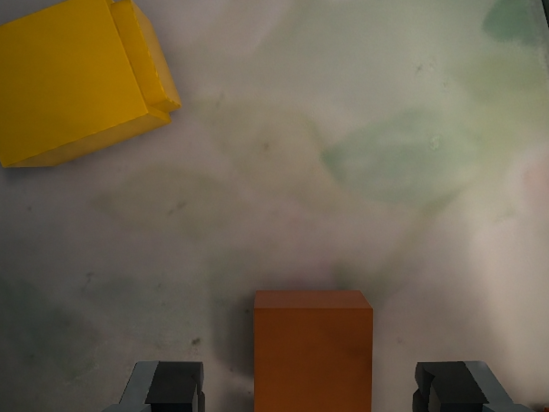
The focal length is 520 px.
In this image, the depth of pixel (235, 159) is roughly 6.2 in.
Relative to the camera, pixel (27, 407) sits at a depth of 6.5 in.
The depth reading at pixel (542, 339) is 6.5 in.
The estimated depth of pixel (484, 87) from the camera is 6.2 in.
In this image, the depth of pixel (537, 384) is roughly 6.5 in.
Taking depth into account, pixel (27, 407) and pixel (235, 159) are 4.0 in apart.
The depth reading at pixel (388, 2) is 6.1 in.
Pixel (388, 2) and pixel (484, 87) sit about 1.5 in from each other.
